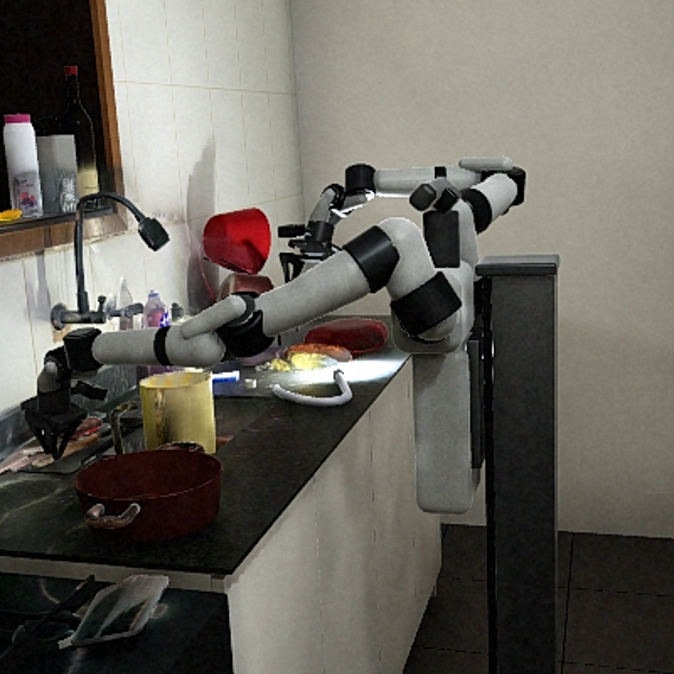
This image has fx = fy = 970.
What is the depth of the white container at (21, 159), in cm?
190.3
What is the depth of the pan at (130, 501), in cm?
136.1
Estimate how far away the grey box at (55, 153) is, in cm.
209.3
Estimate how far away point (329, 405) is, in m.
2.001
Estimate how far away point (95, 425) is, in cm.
189.2
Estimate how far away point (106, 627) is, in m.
1.117
